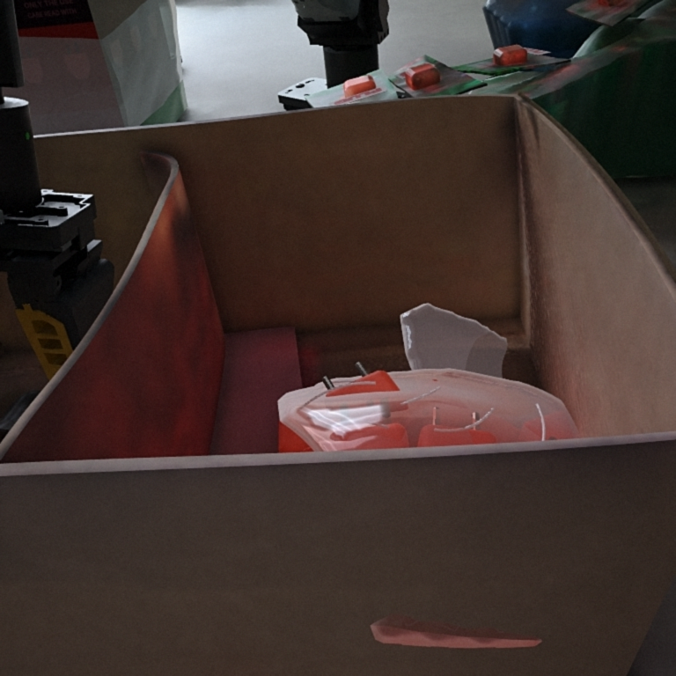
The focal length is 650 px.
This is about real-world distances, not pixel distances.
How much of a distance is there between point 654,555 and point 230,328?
1.035 feet

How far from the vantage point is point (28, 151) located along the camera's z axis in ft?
0.978

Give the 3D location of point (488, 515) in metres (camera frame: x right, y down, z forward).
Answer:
(0.043, 0.051, 0.187)

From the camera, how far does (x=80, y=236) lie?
306 mm

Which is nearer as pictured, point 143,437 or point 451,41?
point 143,437

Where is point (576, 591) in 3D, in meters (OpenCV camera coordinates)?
(0.078, 0.083, 0.214)

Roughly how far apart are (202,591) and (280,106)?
2.368 ft

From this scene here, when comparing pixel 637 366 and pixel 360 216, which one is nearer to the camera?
pixel 637 366

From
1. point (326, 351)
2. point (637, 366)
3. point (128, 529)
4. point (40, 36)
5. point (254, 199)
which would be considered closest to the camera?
point (128, 529)

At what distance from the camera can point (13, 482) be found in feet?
0.590

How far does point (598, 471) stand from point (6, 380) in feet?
1.319

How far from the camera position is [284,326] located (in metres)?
0.453

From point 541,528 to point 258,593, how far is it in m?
0.094

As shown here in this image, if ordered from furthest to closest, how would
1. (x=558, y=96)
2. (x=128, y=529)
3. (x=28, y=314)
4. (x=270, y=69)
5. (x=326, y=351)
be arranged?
(x=270, y=69), (x=558, y=96), (x=326, y=351), (x=28, y=314), (x=128, y=529)

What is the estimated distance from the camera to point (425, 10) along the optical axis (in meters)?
1.133

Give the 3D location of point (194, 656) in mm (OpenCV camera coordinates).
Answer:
(-54, 119, 243)

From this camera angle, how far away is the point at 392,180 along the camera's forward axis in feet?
1.308

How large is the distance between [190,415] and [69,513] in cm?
15.2

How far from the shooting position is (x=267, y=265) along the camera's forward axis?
0.430 metres

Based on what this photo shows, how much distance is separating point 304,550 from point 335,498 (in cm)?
2.8

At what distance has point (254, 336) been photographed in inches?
17.67

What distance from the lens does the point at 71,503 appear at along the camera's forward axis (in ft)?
0.609
